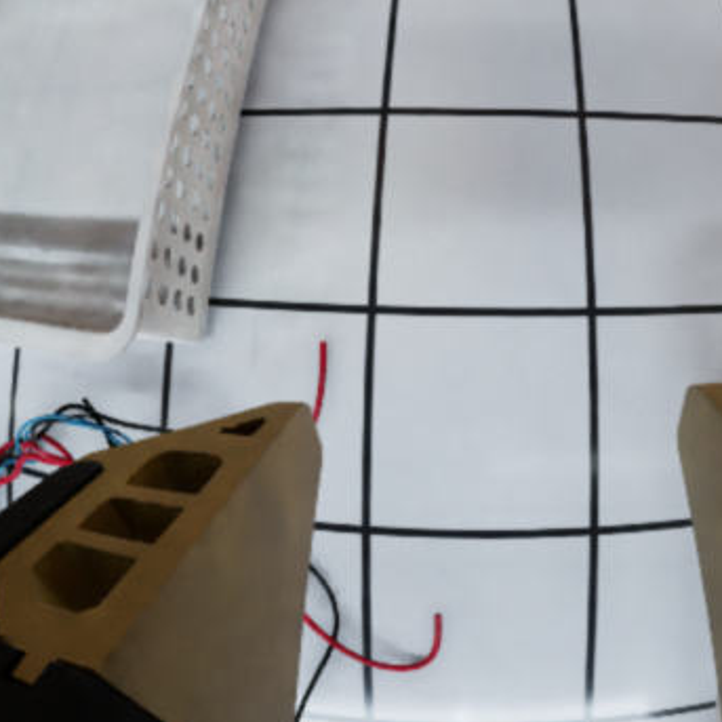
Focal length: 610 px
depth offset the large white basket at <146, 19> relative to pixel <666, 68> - 0.052 m.
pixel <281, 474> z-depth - 0.087 m.
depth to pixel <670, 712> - 0.239 m.
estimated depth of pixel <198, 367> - 0.290 m.
